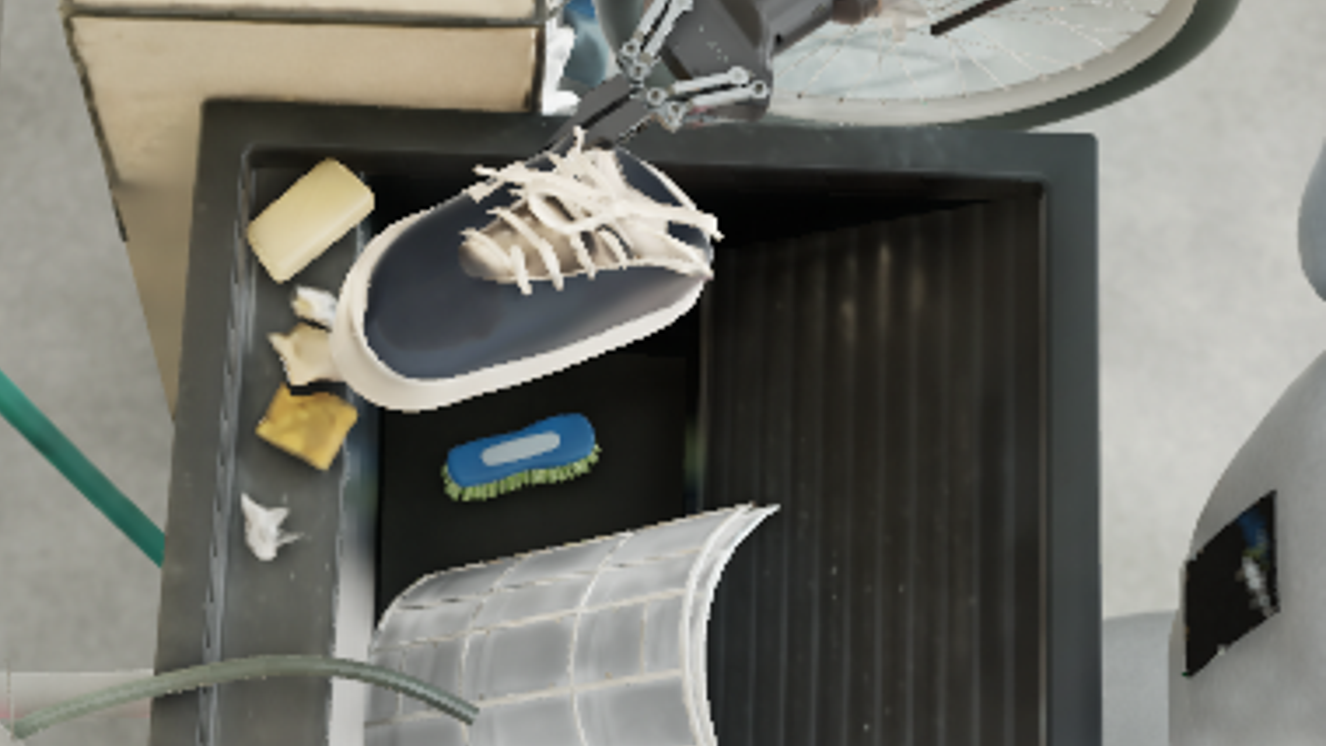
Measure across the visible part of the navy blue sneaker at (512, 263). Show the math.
True size ≈ 10.8 cm
Opposite edges: (478, 185), (559, 369)
Size in pixels = √((559 − 478)² + (369 − 185)²) = 201 px
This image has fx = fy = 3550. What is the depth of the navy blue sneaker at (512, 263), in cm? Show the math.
Distance from the camera = focal length × true size / size in pixels = 3550 × 10.8 / 201 = 190.7 cm
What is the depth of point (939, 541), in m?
2.374
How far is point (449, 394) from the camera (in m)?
1.863
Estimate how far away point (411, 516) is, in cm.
263.6
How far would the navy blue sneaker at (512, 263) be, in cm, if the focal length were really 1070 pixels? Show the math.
Distance from the camera = focal length × true size / size in pixels = 1070 × 10.8 / 201 = 57.5 cm
